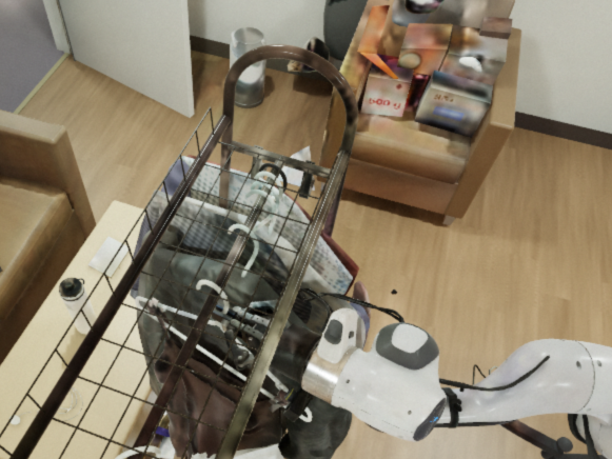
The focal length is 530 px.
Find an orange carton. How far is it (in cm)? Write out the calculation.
Pixel: (431, 52)
Edge pixels: (418, 73), (430, 24)
Size in the image = sqrt((430 - 418)^2 + (73 - 24)^2) = 50 px
True size: about 22.8 cm
Depth = focal length * true size / size in the image = 530 * 22.8 / 50 = 241.7 cm
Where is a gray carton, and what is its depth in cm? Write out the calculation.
Pixel: (442, 96)
Edge pixels: (422, 94), (485, 112)
Size in the image = sqrt((485 - 422)^2 + (112 - 94)^2) = 66 px
True size: about 28.0 cm
Depth = focal length * true size / size in the image = 530 * 28.0 / 66 = 224.8 cm
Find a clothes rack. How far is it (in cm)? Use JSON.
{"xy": [249, 393], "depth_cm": 63.2}
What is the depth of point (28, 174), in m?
2.187
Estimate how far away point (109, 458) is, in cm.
161.4
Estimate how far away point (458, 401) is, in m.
0.815
